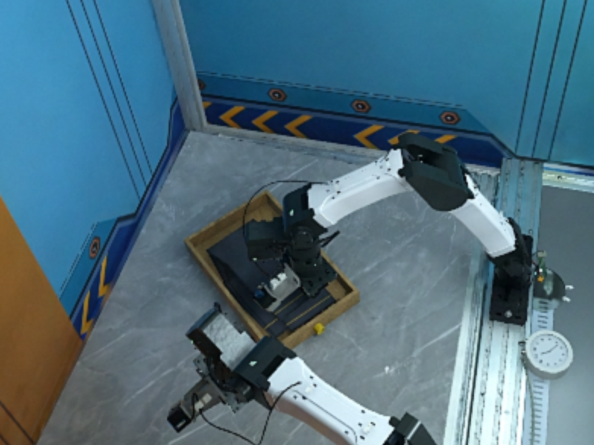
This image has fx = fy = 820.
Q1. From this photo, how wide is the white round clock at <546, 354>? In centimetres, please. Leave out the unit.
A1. 9

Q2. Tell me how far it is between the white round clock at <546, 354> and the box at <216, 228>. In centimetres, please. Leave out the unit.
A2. 70

